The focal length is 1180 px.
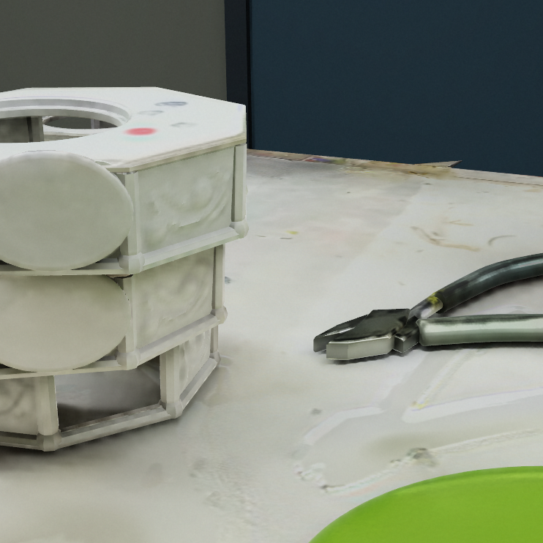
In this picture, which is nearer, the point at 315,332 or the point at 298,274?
the point at 315,332

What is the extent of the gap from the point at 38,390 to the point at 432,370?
0.155 meters

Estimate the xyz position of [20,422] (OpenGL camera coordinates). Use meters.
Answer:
(-0.084, -0.051, -0.402)

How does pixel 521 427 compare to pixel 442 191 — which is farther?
pixel 442 191

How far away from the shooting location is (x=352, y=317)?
513mm

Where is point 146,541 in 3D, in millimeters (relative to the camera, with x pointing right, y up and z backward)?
(-37, -80, -351)

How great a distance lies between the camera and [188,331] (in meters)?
0.399

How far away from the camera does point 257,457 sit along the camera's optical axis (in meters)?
0.397

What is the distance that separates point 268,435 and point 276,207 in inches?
10.79

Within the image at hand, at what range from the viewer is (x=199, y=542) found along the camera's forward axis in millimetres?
349

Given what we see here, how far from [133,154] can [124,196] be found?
0.058ft

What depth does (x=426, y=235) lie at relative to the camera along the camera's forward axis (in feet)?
2.031

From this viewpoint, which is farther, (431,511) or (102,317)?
(102,317)

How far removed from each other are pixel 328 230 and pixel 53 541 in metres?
0.310

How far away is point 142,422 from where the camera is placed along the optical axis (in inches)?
16.37

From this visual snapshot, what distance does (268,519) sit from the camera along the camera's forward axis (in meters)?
0.360

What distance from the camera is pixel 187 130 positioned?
15.37 inches
